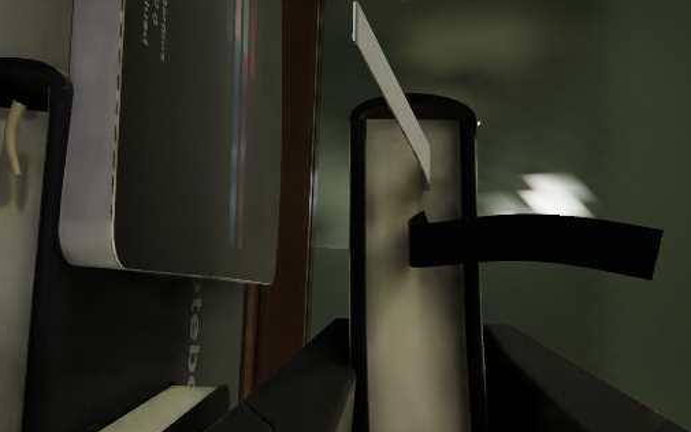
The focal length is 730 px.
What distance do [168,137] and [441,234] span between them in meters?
0.094

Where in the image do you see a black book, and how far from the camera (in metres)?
[419,347], 0.088 metres

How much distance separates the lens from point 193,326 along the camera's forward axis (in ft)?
0.783

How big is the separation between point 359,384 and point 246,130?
17.7 centimetres

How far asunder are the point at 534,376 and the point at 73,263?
0.088 meters

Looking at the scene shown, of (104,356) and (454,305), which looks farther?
(104,356)

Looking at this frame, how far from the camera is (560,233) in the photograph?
0.076 metres

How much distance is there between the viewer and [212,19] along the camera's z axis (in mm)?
198

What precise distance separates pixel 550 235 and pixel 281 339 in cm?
32.4

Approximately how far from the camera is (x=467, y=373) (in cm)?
8.6

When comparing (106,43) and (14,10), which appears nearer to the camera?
(106,43)

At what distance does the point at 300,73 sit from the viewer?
0.394 metres

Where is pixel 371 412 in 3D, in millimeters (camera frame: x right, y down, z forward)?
(3, 23, 87)

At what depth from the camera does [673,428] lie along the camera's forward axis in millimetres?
72

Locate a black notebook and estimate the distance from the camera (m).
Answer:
(185, 203), 0.174 m

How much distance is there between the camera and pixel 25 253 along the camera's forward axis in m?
0.133

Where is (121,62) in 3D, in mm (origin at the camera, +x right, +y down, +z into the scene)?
(-41, -28, 133)

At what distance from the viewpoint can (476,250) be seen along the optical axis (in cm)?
8.1

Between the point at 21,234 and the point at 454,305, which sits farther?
the point at 21,234
